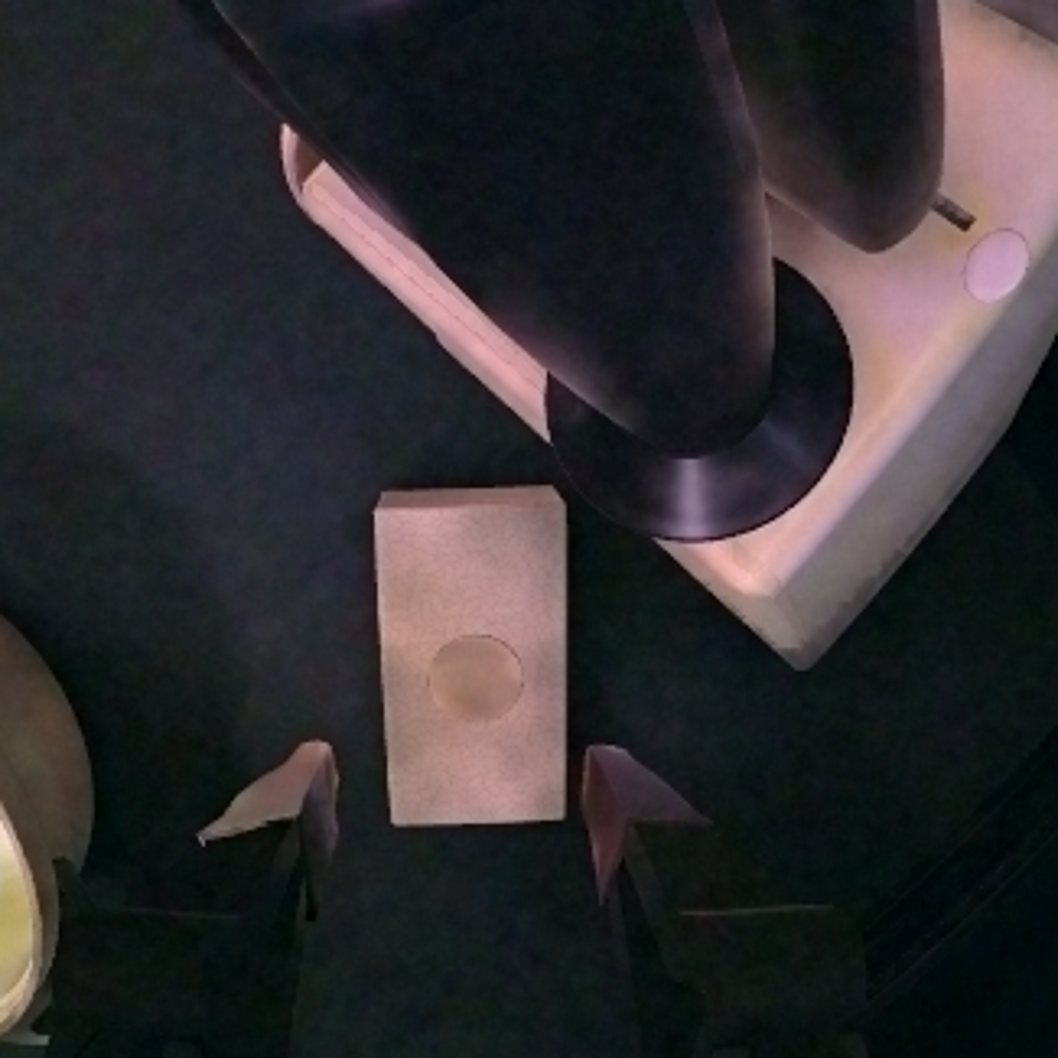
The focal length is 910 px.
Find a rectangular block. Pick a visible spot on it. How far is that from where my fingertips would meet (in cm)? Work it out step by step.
Where the fingertips would meet: pixel (461, 767), depth: about 16.7 cm
Rectangular block: pixel (506, 597), depth: about 17.9 cm
Ahead = object depth - fingertip depth = 17.9 - 16.7 = 1.2 cm
Right of the fingertips: about 0.9 cm
Down from the fingertips: about -3.2 cm
Straight-line distance = sqrt(ahead^2 + right^2 + down^2) = sqrt(1.2^2 + 0.9^2 + (-3.2)^2) = 3.5 cm
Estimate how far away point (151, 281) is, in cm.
19.7
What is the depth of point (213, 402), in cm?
19.9
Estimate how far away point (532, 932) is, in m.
0.211
